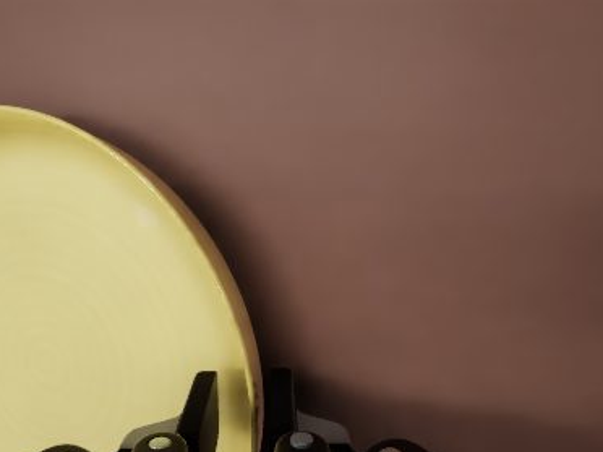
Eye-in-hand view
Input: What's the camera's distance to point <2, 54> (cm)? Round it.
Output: It's roughly 18 cm from the lens.
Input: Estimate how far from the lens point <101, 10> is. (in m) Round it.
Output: Approximately 0.16 m.
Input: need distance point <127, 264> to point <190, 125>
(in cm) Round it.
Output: About 5 cm.
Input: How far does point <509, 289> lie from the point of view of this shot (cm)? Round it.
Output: Around 14 cm.
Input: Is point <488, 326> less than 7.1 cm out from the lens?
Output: no
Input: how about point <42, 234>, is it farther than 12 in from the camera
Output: no
